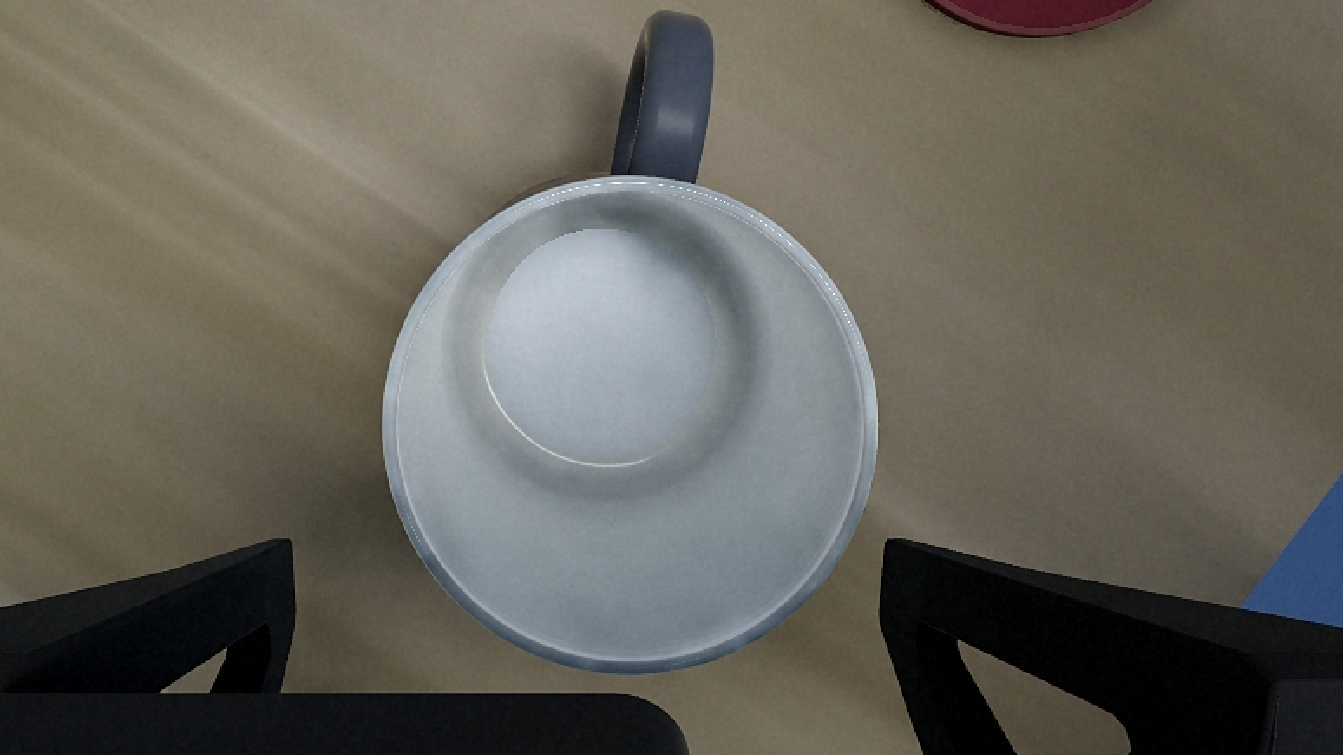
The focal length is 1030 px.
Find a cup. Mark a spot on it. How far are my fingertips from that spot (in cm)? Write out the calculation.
Where the fingertips would meet: at (587, 578), depth ≈ 15.7 cm
Cup: at (710, 472), depth ≈ 23.7 cm
Ahead = object depth - fingertip depth = 23.7 - 15.7 = 8.0 cm
Right of the fingertips ≈ 3.3 cm
Down from the fingertips ≈ 0.0 cm
Total distance = sqrt(ahead^2 + right^2 + down^2) = sqrt(8.0^2 + 3.3^2 + 0.0^2) = 8.7 cm
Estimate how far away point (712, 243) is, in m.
0.24
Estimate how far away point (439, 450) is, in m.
0.20
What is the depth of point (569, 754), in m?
0.07
